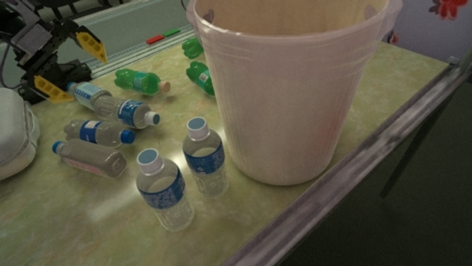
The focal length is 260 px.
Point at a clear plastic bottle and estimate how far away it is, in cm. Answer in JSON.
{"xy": [165, 194], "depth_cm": 36.1}
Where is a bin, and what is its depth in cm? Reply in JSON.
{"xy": [271, 112], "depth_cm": 35.3}
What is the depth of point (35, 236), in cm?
46.5
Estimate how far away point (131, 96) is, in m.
0.738
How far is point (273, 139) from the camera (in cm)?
39.3
